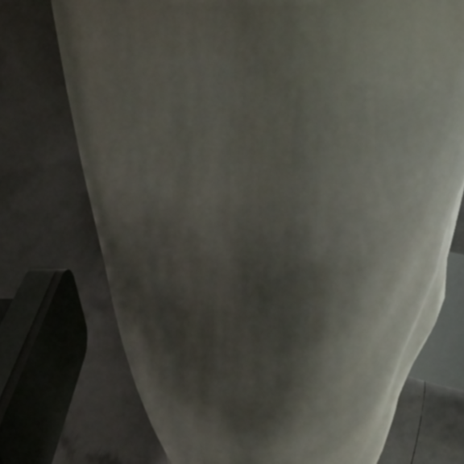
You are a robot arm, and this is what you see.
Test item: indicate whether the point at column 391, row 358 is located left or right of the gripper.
From what I can see, right.
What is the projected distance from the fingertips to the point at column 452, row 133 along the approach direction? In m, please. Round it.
0.01m along the approach axis.
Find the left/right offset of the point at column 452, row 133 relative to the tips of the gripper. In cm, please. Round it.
Roughly 3cm right for the point at column 452, row 133.
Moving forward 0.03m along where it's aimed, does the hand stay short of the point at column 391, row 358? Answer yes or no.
No.
